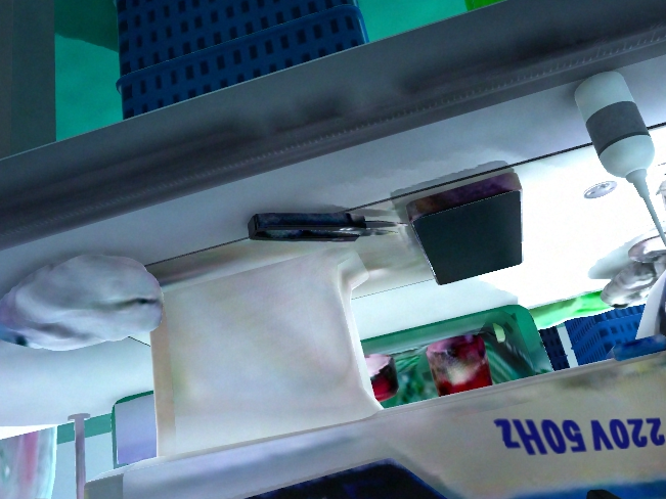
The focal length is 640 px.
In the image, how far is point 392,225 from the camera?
1.417 ft

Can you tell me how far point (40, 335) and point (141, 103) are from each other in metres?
0.673

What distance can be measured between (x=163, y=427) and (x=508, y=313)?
0.399 metres

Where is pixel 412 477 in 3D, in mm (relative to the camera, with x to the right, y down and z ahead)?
(48, 137, 384)

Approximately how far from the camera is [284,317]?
45.7 cm

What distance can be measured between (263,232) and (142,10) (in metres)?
0.858

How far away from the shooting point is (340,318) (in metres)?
0.458

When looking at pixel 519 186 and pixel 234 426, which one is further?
pixel 234 426

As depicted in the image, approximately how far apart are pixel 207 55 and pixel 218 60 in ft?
0.081

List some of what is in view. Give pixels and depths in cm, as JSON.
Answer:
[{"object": "pale bottle-shaped container", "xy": [617, 116], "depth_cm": 31.1}, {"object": "flat rectangular block", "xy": [480, 234], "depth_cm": 45.7}, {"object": "white grey rag", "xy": [87, 304], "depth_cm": 40.4}]

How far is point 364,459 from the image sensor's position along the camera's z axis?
1.303 feet

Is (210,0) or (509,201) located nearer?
(509,201)

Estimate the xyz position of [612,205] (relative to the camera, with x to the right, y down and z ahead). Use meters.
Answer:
(0.214, -0.034, 0.490)

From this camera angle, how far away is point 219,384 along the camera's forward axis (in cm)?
45.0

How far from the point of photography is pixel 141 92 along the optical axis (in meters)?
1.037

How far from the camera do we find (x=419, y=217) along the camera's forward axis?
41.1 cm

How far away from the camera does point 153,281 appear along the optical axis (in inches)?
16.61

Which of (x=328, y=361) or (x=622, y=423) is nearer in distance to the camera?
(x=622, y=423)
